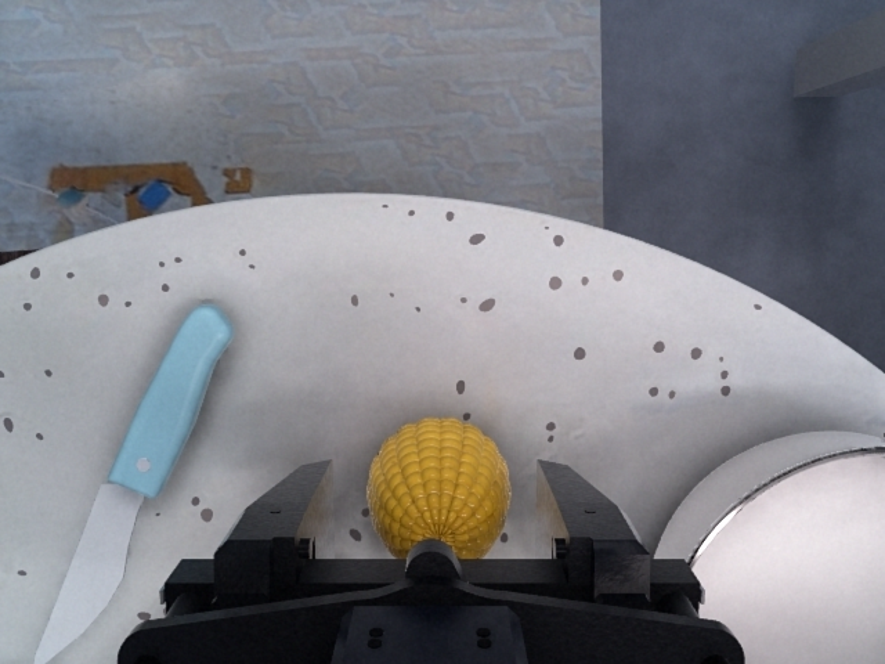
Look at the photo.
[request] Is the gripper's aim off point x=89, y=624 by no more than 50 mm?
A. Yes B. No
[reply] B
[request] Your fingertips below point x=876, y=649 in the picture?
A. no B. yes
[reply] A
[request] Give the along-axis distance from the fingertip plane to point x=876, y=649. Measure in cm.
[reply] 1.2 cm
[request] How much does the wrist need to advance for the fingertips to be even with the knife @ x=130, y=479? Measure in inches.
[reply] 0.2 in
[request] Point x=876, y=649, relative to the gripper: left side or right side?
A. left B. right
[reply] B
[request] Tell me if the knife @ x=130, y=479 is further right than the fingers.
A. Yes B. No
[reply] B
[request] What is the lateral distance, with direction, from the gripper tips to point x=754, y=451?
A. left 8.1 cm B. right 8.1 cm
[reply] B
